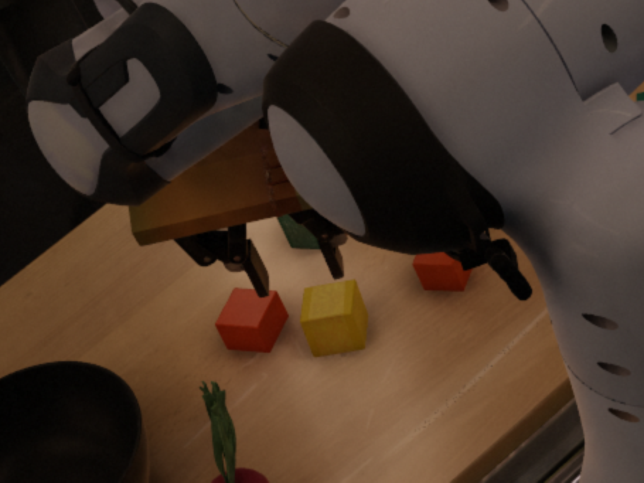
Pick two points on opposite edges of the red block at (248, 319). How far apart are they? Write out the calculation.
True size ~ 4.8 cm
Edges: (218, 317), (284, 322)
Size in the image = sqrt((284 - 218)**2 + (322 - 317)**2) = 66 px
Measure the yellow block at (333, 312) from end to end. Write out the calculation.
True size ~ 5.0 cm
Edges: (328, 283), (340, 354)
Size in the image = sqrt((340 - 328)**2 + (354 - 283)**2) = 72 px
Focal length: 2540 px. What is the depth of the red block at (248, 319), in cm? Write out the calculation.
Distance = focal length * true size / size in the image = 2540 * 4.8 / 66 = 184.7 cm
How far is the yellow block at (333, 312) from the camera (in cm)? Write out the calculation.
Distance = focal length * true size / size in the image = 2540 * 5.0 / 72 = 176.4 cm
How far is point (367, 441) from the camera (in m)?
1.727
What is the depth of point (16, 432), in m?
1.789
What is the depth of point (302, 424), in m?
1.755
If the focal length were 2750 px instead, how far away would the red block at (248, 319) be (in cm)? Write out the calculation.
Distance = focal length * true size / size in the image = 2750 * 4.8 / 66 = 200.0 cm
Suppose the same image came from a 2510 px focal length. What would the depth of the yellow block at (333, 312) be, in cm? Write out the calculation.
Distance = focal length * true size / size in the image = 2510 * 5.0 / 72 = 174.3 cm
